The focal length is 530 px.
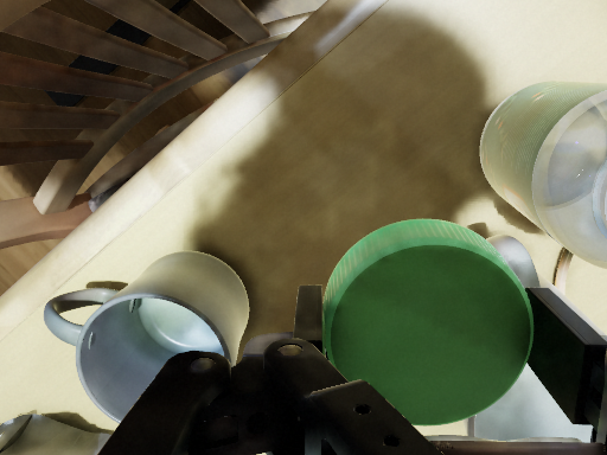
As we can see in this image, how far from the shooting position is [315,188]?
352 millimetres

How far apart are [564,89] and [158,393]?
9.61 inches

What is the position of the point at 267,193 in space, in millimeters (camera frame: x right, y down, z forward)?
(-24, -23, 355)

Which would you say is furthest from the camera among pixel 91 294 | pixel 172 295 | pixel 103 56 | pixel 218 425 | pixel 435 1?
pixel 103 56

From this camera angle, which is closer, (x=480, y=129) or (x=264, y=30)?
(x=480, y=129)

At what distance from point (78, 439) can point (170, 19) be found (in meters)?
0.32

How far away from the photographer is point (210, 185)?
1.167 ft

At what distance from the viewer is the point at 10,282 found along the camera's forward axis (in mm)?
1256

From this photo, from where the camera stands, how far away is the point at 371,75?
0.33m

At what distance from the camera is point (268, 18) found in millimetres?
1052

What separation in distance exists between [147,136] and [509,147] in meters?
0.98

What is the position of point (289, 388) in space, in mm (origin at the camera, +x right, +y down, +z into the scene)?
(-3, 31, 103)

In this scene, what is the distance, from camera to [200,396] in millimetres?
101

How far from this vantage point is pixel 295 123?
34.0 cm

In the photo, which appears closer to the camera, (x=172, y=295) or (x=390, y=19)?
(x=172, y=295)

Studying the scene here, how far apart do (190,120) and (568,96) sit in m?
0.51

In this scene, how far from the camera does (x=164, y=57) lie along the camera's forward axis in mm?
476
